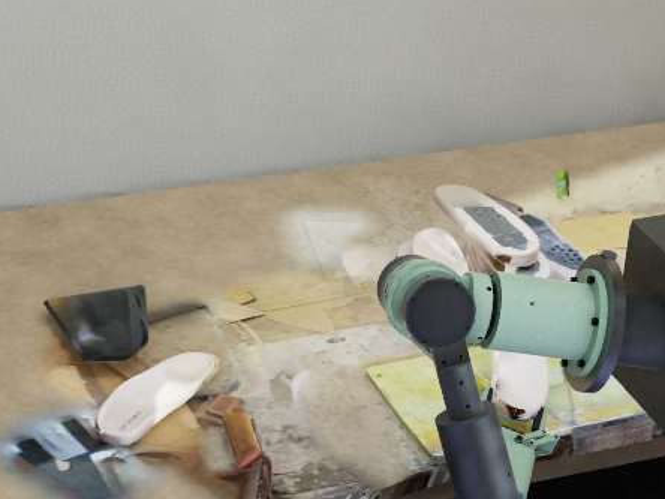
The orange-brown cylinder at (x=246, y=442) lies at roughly 278 cm from the camera.
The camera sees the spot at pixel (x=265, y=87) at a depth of 357 cm.
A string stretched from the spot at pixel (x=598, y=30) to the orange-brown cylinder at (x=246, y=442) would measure 141 cm.
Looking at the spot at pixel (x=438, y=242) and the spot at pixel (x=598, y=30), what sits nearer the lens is the spot at pixel (x=438, y=242).
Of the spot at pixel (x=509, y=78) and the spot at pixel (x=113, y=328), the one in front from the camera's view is the spot at pixel (x=113, y=328).
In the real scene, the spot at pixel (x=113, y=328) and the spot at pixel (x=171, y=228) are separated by 44 cm, point to point.
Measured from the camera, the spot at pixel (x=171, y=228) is 341 cm away.
